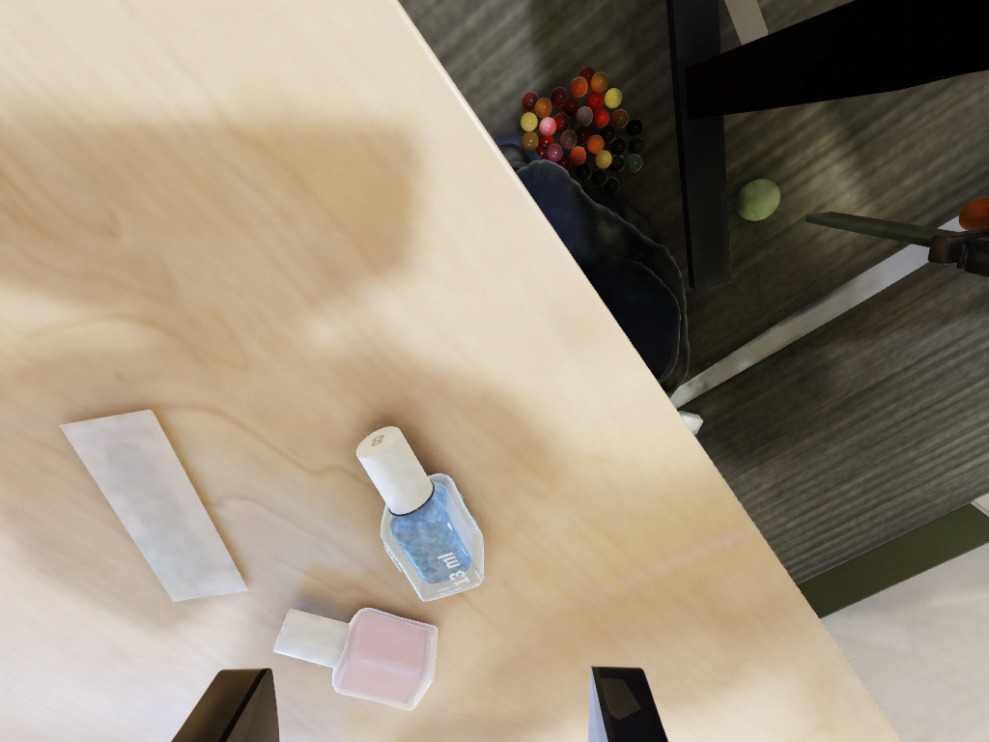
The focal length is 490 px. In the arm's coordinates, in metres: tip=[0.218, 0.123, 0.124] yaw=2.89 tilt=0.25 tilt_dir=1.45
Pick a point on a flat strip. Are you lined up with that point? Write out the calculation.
Flat strip: pixel (183, 565)
Spot straight below the gripper: (458, 376)
Error right in the image ~ -0.121 m
Error up in the image ~ -0.088 m
Image right, in the arm's axes = (cos(yaw), sin(yaw)) = (cos(2.89), sin(2.89)) = (-0.969, 0.249)
Image up, in the arm's axes = (-sin(yaw), cos(yaw)) = (-0.249, -0.969)
Move = error right * image right + error up * image up = -0.121 * (-0.969, 0.249) + (-0.088) * (-0.249, -0.969) = (0.139, 0.055) m
Goal = tip + move = (0.218, 0.123) + (0.139, 0.055) = (0.357, 0.178) m
Length of the move = sqrt(0.139**2 + 0.055**2) = 0.149 m
Lined up (within 0.02 m)? 0.149 >= 0.02, so no
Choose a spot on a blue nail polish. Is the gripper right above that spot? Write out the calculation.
Blue nail polish: pixel (440, 534)
Spot straight below the gripper: (458, 376)
Error right in the image ~ -0.007 m
Error up in the image ~ -0.049 m
Image right, in the arm's axes = (cos(yaw), sin(yaw)) = (cos(2.89), sin(2.89)) = (-0.969, 0.249)
Image up, in the arm's axes = (-sin(yaw), cos(yaw)) = (-0.249, -0.969)
Move = error right * image right + error up * image up = -0.007 * (-0.969, 0.249) + (-0.049) * (-0.249, -0.969) = (0.019, 0.046) m
Goal = tip + move = (0.218, 0.123) + (0.019, 0.046) = (0.237, 0.169) m
Length of the move = sqrt(0.019**2 + 0.046**2) = 0.050 m
Lined up (within 0.02 m)? 0.050 >= 0.02, so no
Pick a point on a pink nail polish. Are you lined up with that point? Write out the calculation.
Pink nail polish: pixel (369, 667)
Spot straight below the gripper: (458, 376)
Error right in the image ~ -0.041 m
Error up in the image ~ -0.123 m
Image right, in the arm's axes = (cos(yaw), sin(yaw)) = (cos(2.89), sin(2.89)) = (-0.969, 0.249)
Image up, in the arm's axes = (-sin(yaw), cos(yaw)) = (-0.249, -0.969)
Move = error right * image right + error up * image up = -0.041 * (-0.969, 0.249) + (-0.123) * (-0.249, -0.969) = (0.070, 0.109) m
Goal = tip + move = (0.218, 0.123) + (0.070, 0.109) = (0.288, 0.232) m
Length of the move = sqrt(0.070**2 + 0.109**2) = 0.130 m
Lined up (within 0.02 m)? 0.130 >= 0.02, so no
